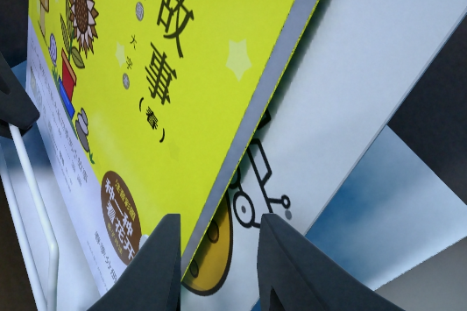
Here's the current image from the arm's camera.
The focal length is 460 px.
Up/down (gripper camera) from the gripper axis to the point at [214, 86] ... up
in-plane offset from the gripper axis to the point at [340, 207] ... right by 0.055 metres, then down by 0.051 metres
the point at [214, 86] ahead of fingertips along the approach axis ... 0.013 metres
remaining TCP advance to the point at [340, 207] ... 0.077 metres
